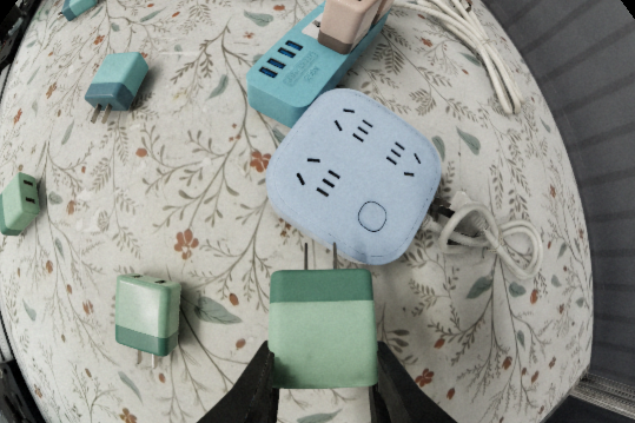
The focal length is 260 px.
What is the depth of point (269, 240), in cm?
17.0
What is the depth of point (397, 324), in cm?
18.0
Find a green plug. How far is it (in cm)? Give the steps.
Position in the image: (323, 345)
Endpoints: (268, 315), (375, 315)
Size in pixels = 375 - 268 = 107 px
Physical size ~ 3.9 cm
Distance = focal length * physical size / size in pixels = 260 * 3.9 / 107 = 9.5 cm
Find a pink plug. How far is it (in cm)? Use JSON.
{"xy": [351, 12], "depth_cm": 11.5}
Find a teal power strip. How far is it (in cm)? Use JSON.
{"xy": [296, 86], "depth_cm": 14.8}
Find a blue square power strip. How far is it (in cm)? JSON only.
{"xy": [389, 172], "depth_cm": 15.3}
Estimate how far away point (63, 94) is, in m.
0.145
